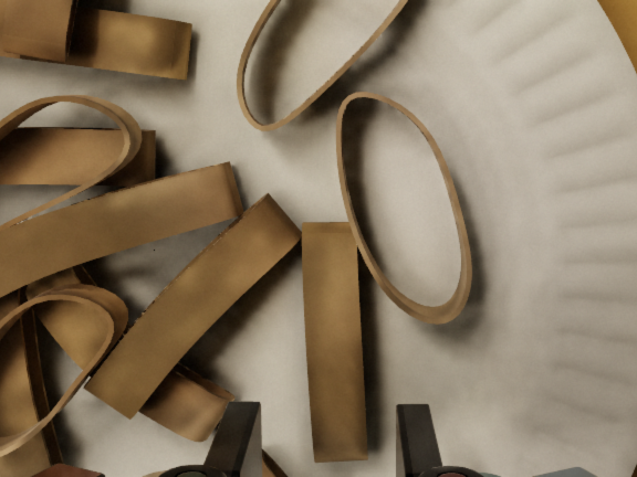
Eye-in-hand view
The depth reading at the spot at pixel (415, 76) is 217 millimeters.
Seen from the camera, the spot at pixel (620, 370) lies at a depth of 211 millimeters.
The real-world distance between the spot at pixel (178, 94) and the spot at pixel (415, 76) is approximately 55 millimeters.
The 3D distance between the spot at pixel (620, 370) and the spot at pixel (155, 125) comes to 122 millimeters.
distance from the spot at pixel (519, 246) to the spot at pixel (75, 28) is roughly 111 millimeters
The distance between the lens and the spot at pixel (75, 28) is 208 millimeters.
